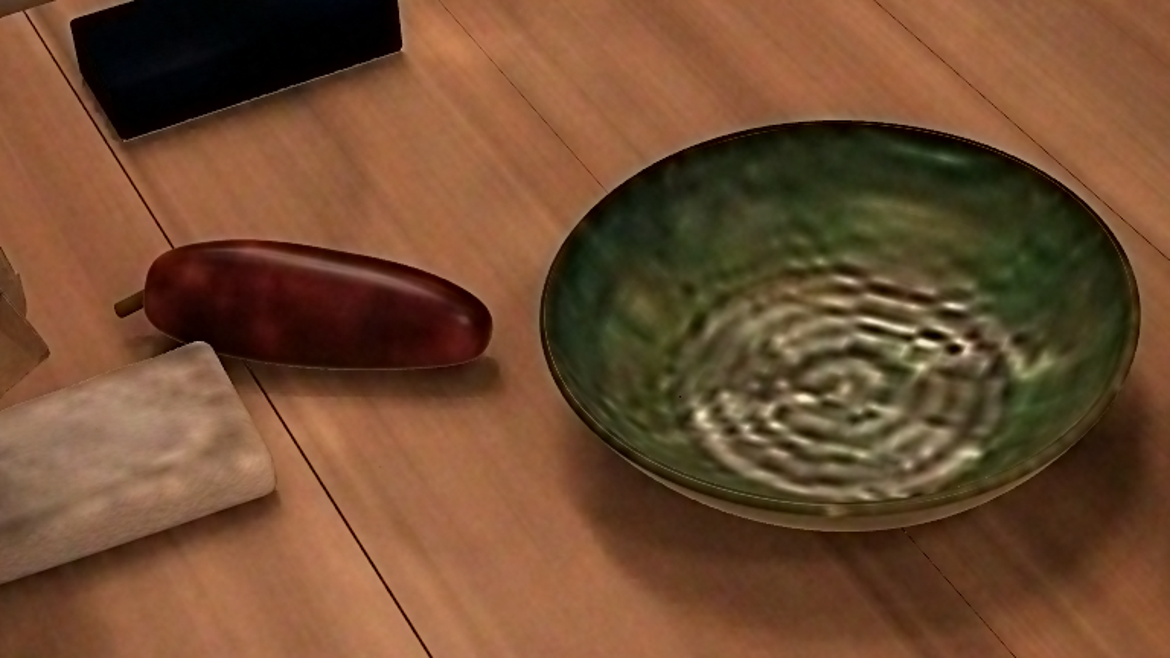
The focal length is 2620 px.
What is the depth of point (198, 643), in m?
0.846
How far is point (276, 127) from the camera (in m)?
1.066
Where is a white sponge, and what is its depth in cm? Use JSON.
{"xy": [172, 472], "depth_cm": 87.5}
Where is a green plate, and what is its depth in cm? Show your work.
Position in the image: (780, 293)
Edges: (539, 325), (1141, 325)
Size in pixels = 1141 - 539 = 602 px
Real size: about 20.1 cm
Depth = focal length * real size / size in pixels = 2620 * 20.1 / 602 = 87.5 cm
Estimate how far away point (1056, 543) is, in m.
0.854
